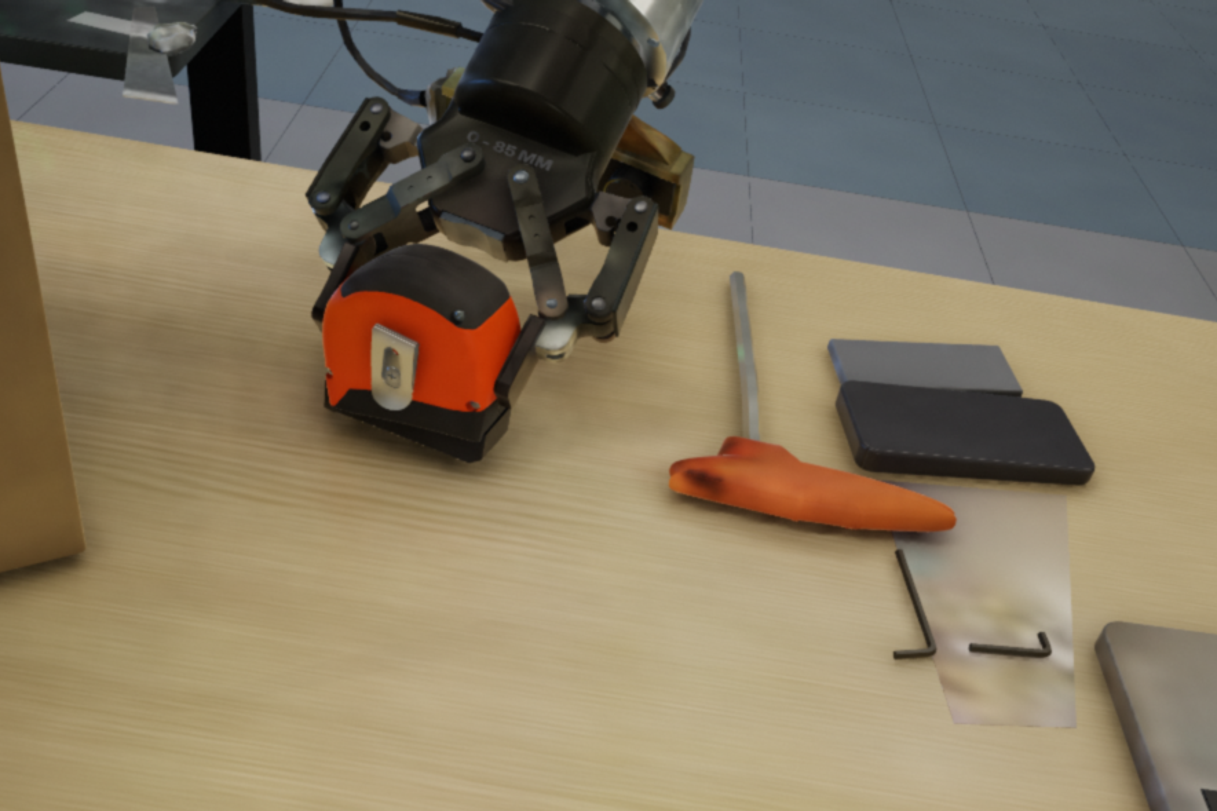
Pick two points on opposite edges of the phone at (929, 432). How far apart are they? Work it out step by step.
Physical span ≈ 12.1 cm
Opposite edges: (841, 424), (1086, 447)
Apparent span = √((1086 − 841)² + (447 − 424)²) = 246 px
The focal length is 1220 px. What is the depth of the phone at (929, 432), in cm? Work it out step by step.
Distance = focal length × physical span / apparent span = 1220 × 12.1 / 246 = 60.0 cm
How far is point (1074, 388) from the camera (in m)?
0.650
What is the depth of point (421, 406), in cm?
51.1
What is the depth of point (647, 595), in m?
0.486
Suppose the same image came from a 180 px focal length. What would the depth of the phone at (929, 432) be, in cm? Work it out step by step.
Distance = focal length × physical span / apparent span = 180 × 12.1 / 246 = 8.9 cm
